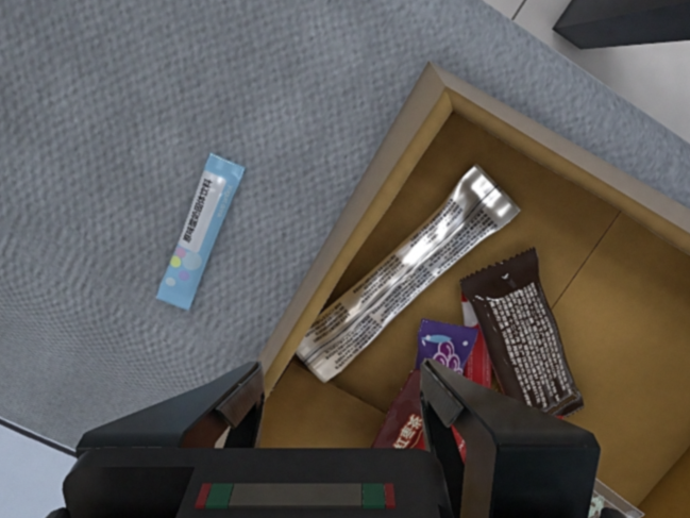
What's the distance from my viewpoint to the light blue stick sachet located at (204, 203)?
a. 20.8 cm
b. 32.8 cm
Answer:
b
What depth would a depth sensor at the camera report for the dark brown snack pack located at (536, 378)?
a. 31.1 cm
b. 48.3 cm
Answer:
a
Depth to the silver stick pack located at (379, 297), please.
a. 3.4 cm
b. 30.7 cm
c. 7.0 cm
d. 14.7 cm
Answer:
b
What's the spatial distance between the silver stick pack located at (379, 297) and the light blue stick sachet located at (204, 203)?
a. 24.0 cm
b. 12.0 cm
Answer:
b
